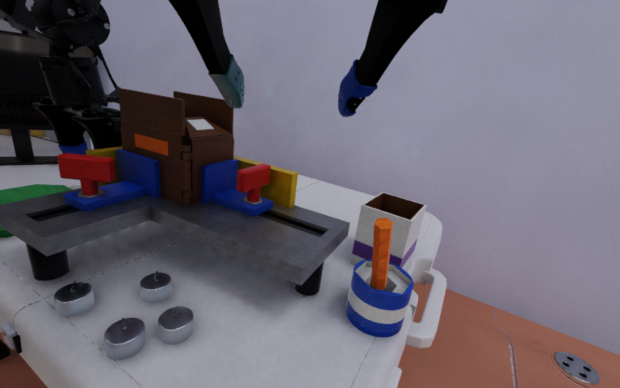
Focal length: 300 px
For this image, is the camera closer to the metal weight at pixel (x=157, y=291) or not, when compared with the box at pixel (x=148, y=120)? Answer: yes
The jig at pixel (x=235, y=204) or the striped cylindrical container at pixel (x=386, y=306), which one's closer? Reply in plain English. Answer: Of the striped cylindrical container at pixel (x=386, y=306) and the jig at pixel (x=235, y=204), the lower depth value goes to the striped cylindrical container.
Let me know the depth of the orange rod at pixel (x=380, y=268). I need it in cm. Reply in plain English. Answer: The camera is separated from the orange rod at pixel (x=380, y=268) by 23.5 centimetres.
Does the spot at pixel (x=522, y=115) lie farther from the camera than the spot at pixel (x=173, y=145)? Answer: yes
